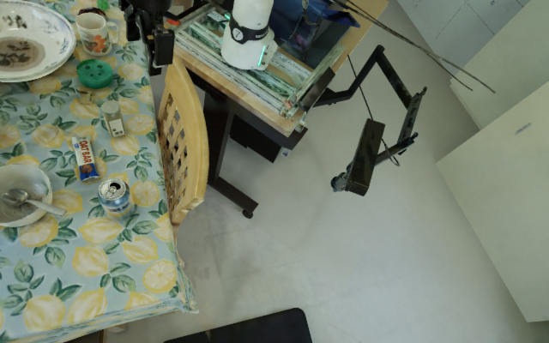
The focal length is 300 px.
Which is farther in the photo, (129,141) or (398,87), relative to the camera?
(398,87)

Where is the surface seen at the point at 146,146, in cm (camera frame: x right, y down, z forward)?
(-37.4, -7.4, 88.2)

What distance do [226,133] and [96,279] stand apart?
72.7 cm

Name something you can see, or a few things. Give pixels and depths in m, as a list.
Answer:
- snack bar [79, 147]: 0.811 m
- silver spoon [15, 197]: 0.714 m
- drink can [112, 196]: 0.668 m
- wooden chair [178, 85]: 0.808 m
- green round scrubbing sponge [100, 69]: 0.926 m
- spice jar [113, 123]: 0.821 m

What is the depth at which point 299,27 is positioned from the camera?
1069 millimetres

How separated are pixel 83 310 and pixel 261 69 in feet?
2.717

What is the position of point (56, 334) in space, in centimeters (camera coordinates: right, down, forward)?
(-50.4, 37.7, 69.8)

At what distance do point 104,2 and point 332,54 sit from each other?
86.4 centimetres

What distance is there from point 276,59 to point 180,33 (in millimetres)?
342

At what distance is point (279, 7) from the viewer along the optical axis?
105.5 centimetres

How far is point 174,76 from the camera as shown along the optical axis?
0.816m

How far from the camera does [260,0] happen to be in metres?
0.829

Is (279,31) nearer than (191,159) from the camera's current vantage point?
No

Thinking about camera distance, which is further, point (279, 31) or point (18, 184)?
point (279, 31)

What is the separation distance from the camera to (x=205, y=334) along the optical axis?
4.364ft

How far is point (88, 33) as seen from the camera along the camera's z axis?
91.9 centimetres

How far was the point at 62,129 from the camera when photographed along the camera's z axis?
2.748 ft

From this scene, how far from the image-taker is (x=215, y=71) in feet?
3.410
